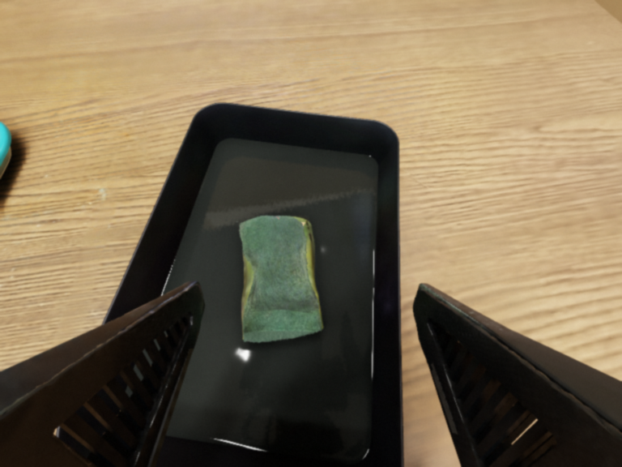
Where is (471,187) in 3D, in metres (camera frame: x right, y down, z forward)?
(0.166, -0.047, 0.238)

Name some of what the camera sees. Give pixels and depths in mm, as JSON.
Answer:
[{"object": "green sponge", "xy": [269, 241], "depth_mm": 176}]

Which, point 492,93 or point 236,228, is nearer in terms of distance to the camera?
point 236,228

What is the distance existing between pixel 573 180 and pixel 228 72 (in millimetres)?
416

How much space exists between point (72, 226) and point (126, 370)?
8.97 inches

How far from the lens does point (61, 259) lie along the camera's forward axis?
0.654 feet

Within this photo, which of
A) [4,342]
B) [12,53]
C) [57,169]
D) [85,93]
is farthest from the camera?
[12,53]

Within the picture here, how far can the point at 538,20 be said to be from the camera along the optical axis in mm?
358

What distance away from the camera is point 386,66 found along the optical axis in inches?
12.10

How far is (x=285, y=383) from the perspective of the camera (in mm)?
163

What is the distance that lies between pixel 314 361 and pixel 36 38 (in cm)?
53.5

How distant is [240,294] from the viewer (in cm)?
18.5

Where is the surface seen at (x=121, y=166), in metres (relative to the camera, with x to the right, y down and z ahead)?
(-0.195, -0.069, 0.237)

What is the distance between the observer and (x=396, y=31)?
0.338 meters

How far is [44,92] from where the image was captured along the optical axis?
27.4 centimetres

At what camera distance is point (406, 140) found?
260 millimetres

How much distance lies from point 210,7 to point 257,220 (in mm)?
387

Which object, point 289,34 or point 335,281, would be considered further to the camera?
point 289,34
